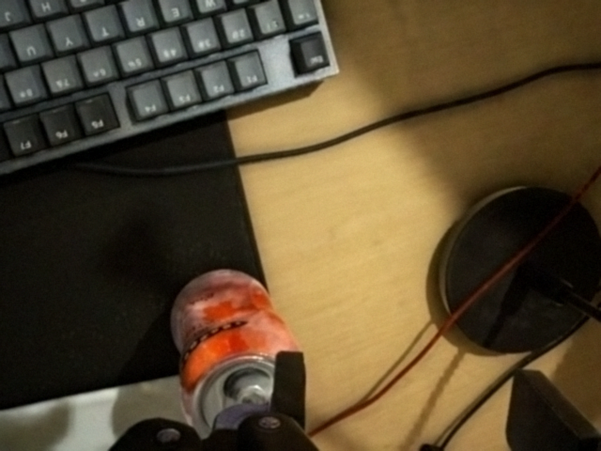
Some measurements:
Prompt: Between the black lamp cord at (485,398) and the black cable at (370,127), which is further from where the shot was taken? Reply in plain English.
Response: The black lamp cord lies farther out.

Prompt: Quick sanity check: the red cable at (496,276) more than 60 centimetres out from the camera?
Response: Nope

Prompt: Tell me the distance from the viewpoint to the point at (215,250). Reply in plain English.
Response: Looks like 38.0 centimetres.

Prompt: Farther one, the point at (246,410) or the point at (561,8)? Reply in plain English.
Response: The point at (561,8) is the farther one.

Prompt: Find the depth of the point at (316,171). Reply in plain English.
Response: The camera is 38.6 centimetres from the point at (316,171).

Prompt: How far is the point at (158,386) from where the picture was taken? Reply in plain English.
Response: Depth: 37.9 centimetres.

Prompt: Q: distance between the point at (561,8) and the black lamp cord at (485,398)? Reply in plain English.
Response: Around 28.2 centimetres, point to point.

